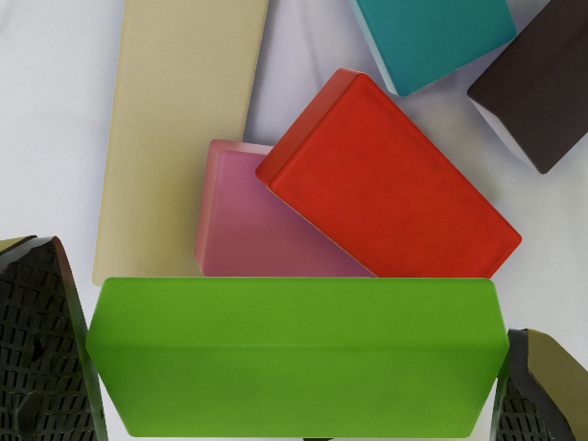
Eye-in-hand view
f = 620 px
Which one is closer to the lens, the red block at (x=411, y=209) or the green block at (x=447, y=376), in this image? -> The green block, it seems.
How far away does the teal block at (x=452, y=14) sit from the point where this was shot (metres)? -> Its depth is about 0.136 metres.
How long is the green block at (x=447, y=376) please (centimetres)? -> 5.9 centimetres end to end.
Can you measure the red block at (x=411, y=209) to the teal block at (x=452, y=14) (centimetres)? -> roughly 4.4 centimetres
